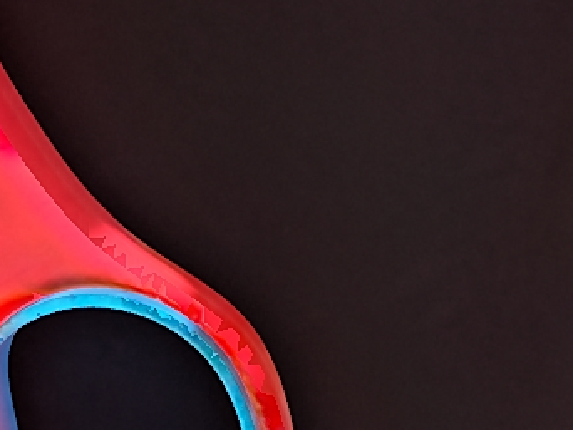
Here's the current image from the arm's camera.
i need the depth for the point at x=523, y=183

Around 116 millimeters.

What's the camera depth reading for the point at x=61, y=82?

Around 114 millimeters.

How far away from the viewer does the point at x=474, y=107 sit?

Around 115 millimeters.

In this picture, how far from the camera is the point at x=414, y=34?

Around 113 millimeters.

